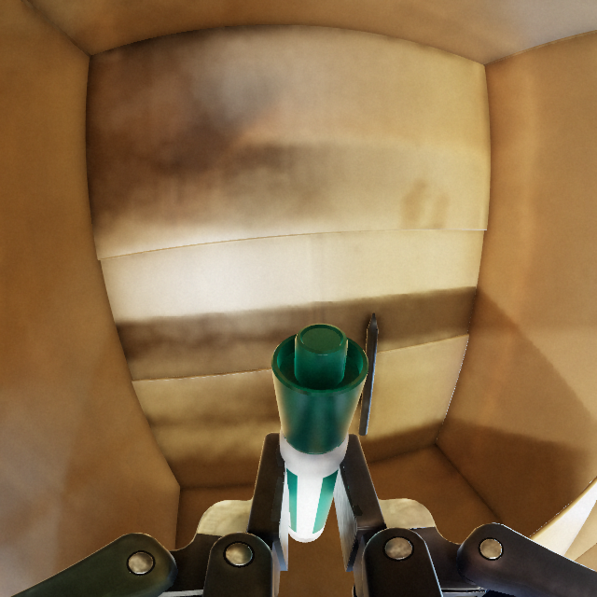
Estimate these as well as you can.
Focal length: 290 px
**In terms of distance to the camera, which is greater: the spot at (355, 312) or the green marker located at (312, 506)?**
The spot at (355, 312).

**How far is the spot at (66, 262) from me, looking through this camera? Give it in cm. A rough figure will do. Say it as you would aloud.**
Fifteen centimetres.

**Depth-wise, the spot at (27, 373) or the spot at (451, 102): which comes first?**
The spot at (27, 373).

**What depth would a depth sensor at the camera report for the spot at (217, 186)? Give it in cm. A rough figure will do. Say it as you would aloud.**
Nineteen centimetres.

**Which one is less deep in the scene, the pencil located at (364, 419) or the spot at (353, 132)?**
The spot at (353, 132).

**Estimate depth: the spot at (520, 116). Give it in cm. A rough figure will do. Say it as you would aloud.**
Seventeen centimetres.

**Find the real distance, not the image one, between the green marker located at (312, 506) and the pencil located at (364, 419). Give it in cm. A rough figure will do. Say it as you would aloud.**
Twenty-two centimetres.

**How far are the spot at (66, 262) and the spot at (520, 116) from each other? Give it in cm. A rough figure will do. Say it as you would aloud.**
Thirty-seven centimetres.

